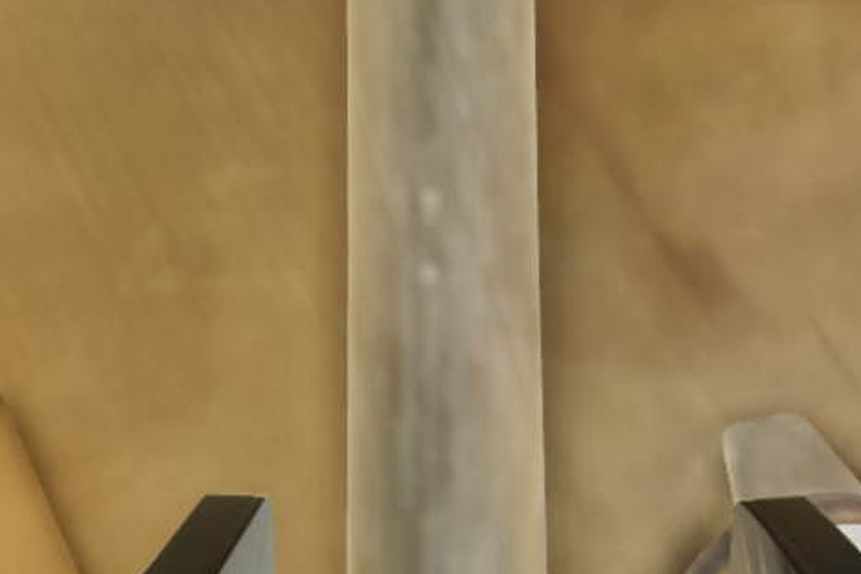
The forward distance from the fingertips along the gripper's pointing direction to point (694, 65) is 83 millimetres.
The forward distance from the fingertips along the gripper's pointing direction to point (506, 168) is 39 millimetres.
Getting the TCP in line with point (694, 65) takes 50 millimetres to the right and 70 millimetres up.
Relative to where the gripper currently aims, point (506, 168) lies 2 millimetres to the right and 46 millimetres up.
